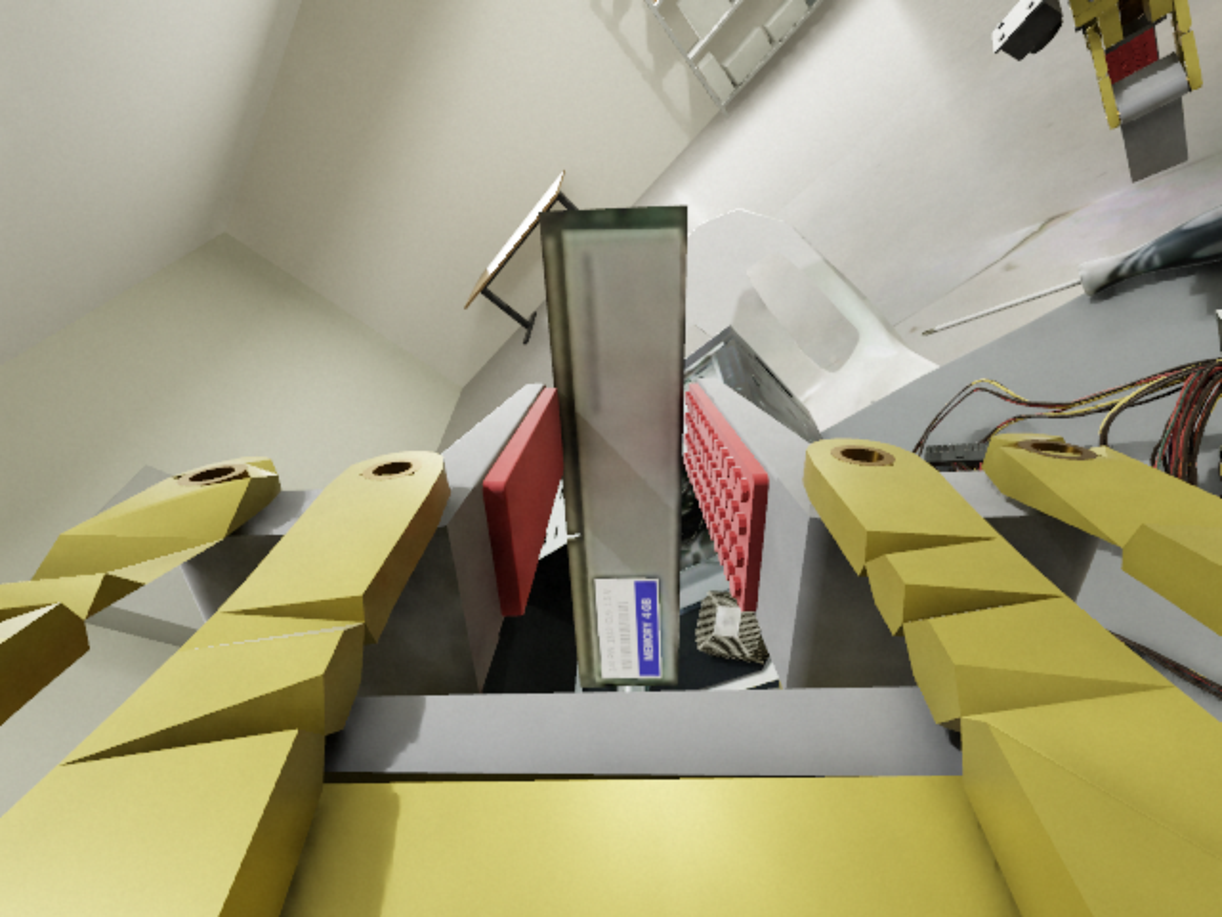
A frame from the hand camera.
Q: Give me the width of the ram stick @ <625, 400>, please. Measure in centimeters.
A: 3.0 cm
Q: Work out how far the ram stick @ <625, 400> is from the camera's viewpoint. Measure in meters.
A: 0.109 m
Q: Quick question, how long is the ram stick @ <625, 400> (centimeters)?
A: 13.1 cm
